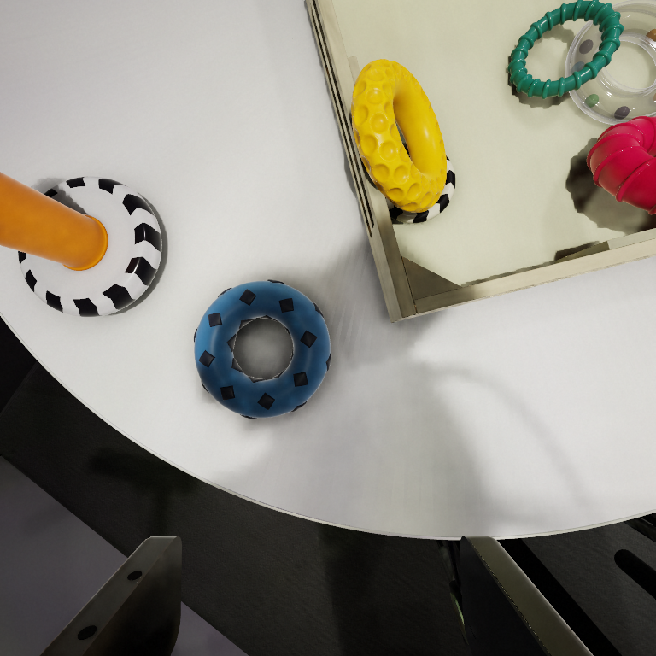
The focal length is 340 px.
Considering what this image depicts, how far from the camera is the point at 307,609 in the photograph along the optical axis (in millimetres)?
1280

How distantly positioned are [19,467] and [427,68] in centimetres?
191.3

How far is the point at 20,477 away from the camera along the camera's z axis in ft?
4.456

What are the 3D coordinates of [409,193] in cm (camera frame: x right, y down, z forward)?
(4.7, -7.8, 19.4)

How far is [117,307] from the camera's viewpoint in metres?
0.242

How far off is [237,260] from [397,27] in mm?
215

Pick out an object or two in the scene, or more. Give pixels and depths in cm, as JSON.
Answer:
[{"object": "dimpled ring", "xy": [398, 94], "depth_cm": 19.7}, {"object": "toy", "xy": [107, 258], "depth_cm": 23.7}, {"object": "green ring", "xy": [606, 20], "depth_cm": 21.3}, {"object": "blue ring", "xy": [217, 339], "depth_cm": 22.9}]

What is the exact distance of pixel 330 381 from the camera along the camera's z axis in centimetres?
25.1

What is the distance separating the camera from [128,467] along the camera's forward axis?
4.425ft

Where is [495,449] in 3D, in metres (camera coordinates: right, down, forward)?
(0.121, 0.088, 0.242)

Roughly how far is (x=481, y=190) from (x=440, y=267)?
6.5 cm

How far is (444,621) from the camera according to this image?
124.5cm

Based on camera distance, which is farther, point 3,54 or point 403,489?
point 3,54

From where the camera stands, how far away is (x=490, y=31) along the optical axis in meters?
0.251

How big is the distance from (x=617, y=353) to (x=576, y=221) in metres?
0.099

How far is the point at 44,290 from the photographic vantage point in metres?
0.238

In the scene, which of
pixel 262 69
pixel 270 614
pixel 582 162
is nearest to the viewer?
pixel 582 162
